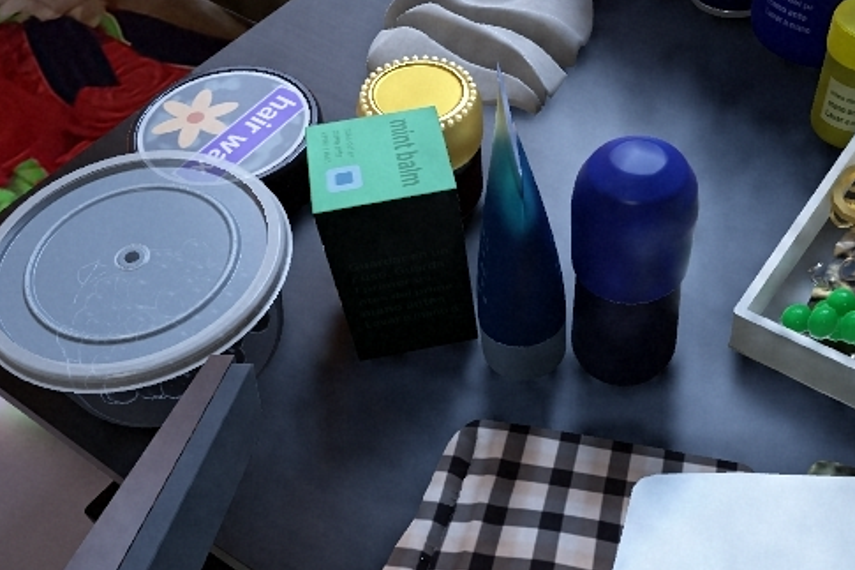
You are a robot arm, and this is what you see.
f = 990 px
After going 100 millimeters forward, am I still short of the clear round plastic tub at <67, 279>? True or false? True.
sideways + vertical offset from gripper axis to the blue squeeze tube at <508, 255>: Left by 15 millimeters, down by 54 millimeters.
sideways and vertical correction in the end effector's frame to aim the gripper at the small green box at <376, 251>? Left by 63 millimeters, down by 64 millimeters.
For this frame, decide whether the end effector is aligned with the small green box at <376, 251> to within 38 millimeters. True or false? False.
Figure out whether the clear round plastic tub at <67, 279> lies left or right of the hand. Left.
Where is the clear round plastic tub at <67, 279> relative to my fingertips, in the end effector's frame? Left by 178 millimeters, down by 77 millimeters, forward by 206 millimeters.
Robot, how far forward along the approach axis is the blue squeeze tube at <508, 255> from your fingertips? 175 millimeters.
